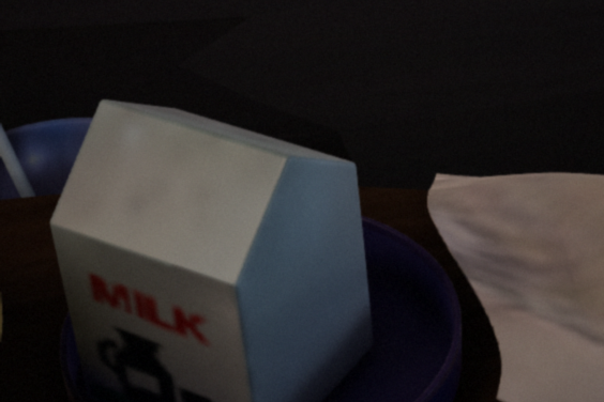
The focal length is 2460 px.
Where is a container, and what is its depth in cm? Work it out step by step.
Position in the image: (221, 217)
Edges: (59, 263), (365, 263)
Apparent span = 365 − 59 = 306 px
True span ≈ 7.0 cm
Depth = focal length × true span ÷ apparent span = 2460 × 7.0 ÷ 306 = 56.3 cm
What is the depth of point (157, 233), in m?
0.53
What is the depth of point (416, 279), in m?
0.60
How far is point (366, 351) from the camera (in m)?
0.58
